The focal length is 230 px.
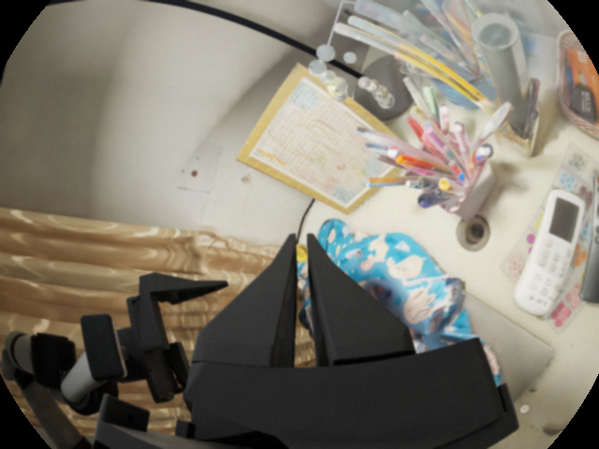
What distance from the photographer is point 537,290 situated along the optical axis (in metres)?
0.143

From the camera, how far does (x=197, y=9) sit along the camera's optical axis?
7.81 inches

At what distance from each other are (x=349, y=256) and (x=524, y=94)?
34.2cm

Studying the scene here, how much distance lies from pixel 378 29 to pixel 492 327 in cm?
33.7

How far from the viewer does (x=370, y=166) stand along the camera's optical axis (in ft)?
1.156

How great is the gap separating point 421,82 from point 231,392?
46.1cm

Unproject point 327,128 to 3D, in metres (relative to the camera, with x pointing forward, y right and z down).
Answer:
(0.304, 0.039, -0.135)

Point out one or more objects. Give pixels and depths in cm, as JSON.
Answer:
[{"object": "white air conditioner remote", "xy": [554, 253], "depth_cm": 13.2}, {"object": "pen", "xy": [369, 134], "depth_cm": 22.4}, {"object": "closed grey laptop", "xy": [510, 354], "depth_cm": 16.4}, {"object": "grey upright tube", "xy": [505, 81], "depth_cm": 10.7}]

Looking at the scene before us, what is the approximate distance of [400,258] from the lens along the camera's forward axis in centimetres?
30.9

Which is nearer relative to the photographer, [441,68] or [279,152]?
[441,68]

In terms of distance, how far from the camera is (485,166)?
0.606 ft

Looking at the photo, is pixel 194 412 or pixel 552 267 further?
pixel 552 267

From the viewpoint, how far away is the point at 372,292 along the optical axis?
1.097ft

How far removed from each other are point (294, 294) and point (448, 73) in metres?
0.221

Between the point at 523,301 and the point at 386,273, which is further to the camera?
the point at 386,273

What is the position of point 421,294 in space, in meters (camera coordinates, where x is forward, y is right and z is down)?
(0.271, 0.165, 0.094)

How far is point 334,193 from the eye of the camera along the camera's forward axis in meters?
0.402

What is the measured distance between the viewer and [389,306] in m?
0.306
